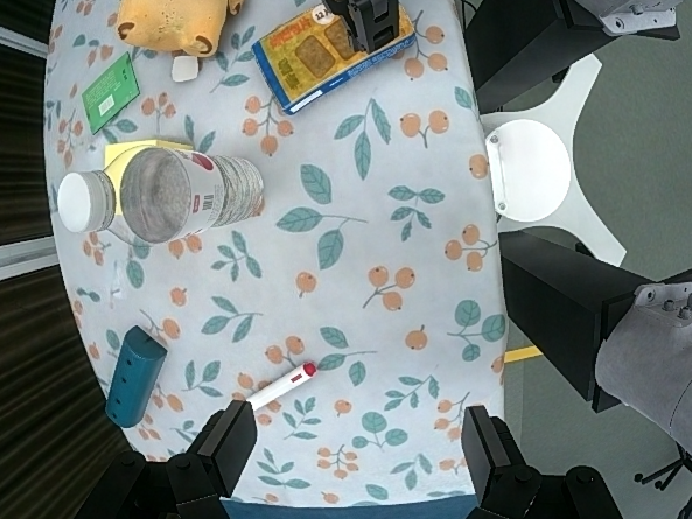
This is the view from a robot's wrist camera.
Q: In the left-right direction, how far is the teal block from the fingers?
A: left: 11.8in
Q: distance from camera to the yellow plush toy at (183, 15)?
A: 9.8in
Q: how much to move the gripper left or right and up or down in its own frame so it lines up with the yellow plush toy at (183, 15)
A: left: 6.9in and up: 10.2in
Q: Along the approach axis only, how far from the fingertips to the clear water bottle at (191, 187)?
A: 3.0in
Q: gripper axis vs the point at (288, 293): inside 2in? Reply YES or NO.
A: NO
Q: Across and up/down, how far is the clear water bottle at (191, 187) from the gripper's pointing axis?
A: left: 4.3in and up: 3.7in
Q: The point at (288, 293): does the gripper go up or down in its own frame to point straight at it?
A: down
